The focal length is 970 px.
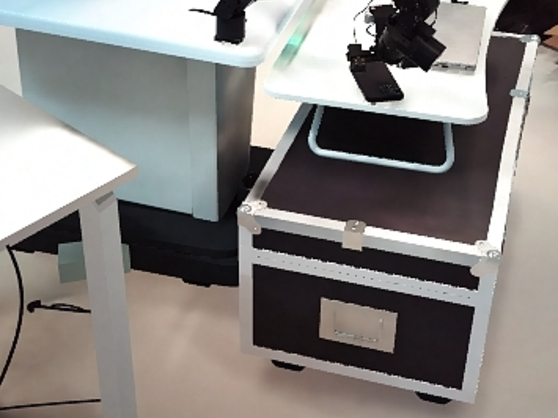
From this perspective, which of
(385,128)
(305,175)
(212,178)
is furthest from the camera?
(212,178)

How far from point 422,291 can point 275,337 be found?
0.365m

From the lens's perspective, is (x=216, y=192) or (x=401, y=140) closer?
(x=401, y=140)

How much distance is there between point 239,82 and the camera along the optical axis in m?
2.423

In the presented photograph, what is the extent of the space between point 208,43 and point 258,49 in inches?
4.14

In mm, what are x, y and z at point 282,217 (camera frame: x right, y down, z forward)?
(6, 17, 1943)

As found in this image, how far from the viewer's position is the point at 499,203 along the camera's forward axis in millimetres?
1994

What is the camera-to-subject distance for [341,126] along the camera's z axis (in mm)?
2248

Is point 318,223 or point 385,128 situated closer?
point 318,223

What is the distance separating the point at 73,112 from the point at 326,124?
2.173 feet

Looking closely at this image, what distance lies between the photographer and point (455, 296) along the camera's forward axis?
1.919 metres

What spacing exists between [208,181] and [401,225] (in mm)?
666

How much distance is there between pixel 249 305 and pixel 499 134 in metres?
0.697

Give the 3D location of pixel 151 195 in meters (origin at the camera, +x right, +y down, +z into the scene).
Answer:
(-0.333, -0.035, 2.534)

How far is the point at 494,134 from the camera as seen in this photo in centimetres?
222.7

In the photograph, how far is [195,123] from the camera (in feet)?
7.626

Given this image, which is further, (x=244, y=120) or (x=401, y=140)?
(x=244, y=120)

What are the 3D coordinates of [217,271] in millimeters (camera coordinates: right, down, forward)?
(-154, 156, 2450)

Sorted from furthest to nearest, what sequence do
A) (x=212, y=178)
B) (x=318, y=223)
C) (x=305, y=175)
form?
(x=212, y=178) → (x=305, y=175) → (x=318, y=223)

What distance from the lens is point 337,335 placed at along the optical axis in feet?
6.773

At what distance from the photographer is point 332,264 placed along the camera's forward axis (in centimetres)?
196.5

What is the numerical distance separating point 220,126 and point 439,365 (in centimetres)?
77.2

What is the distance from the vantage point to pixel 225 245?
2.442 metres
